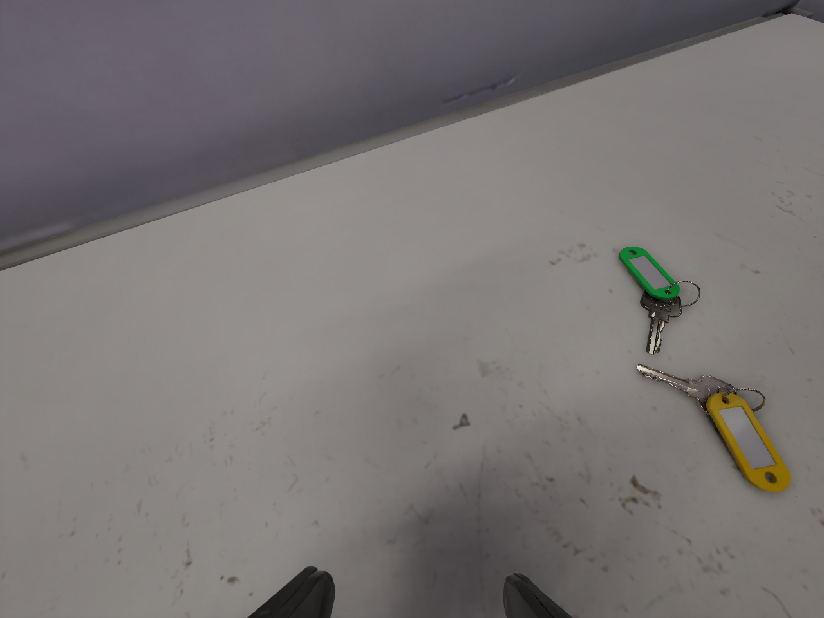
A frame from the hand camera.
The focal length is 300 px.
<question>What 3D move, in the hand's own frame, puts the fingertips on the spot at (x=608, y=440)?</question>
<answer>0.109 m right; 0.026 m down; 0.080 m forward</answer>
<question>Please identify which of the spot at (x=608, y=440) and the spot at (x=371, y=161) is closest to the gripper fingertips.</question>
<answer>The spot at (x=608, y=440)</answer>
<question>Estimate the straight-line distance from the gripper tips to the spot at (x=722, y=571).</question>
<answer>0.160 m</answer>
